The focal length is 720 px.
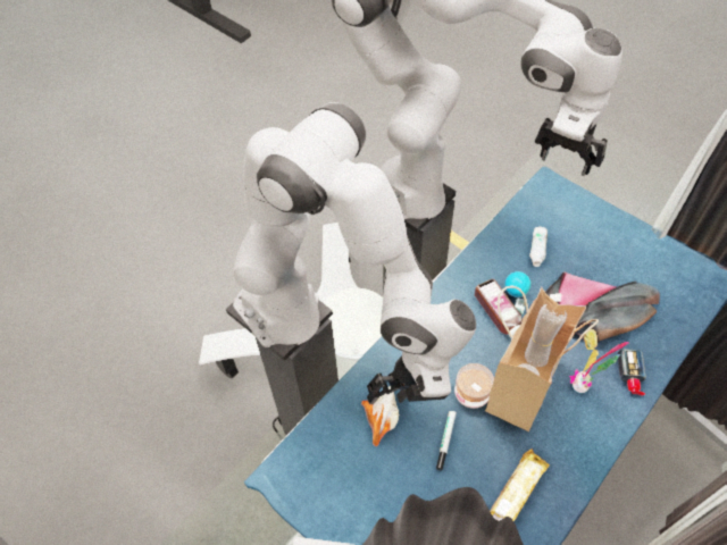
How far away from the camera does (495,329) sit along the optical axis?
175.0 centimetres

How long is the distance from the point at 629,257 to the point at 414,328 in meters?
0.79

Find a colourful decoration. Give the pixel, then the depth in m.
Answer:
[579,382], 1.618 m

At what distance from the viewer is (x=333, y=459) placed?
157.9 centimetres

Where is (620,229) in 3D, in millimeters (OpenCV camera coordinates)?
(683, -113, 1910)

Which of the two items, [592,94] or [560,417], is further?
[560,417]

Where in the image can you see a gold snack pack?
(515, 494)

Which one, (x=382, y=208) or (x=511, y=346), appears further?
(x=511, y=346)

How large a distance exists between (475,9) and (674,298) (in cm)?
89.2

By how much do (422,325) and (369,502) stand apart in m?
0.43

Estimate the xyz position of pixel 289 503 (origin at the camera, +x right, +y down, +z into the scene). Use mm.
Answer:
(-158, 491, 1527)

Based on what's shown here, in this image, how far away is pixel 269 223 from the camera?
52.93 inches

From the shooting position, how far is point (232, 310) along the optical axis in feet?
5.82

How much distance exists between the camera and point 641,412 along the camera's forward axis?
1624mm

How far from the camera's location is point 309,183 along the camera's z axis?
3.702ft

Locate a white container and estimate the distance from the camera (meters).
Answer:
(540, 243), 1.851 meters

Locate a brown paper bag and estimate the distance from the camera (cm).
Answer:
(514,391), 150.5 cm

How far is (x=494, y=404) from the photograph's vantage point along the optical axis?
1.58 m

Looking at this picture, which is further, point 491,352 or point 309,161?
point 491,352

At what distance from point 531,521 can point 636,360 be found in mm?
453

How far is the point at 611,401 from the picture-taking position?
1.64 m
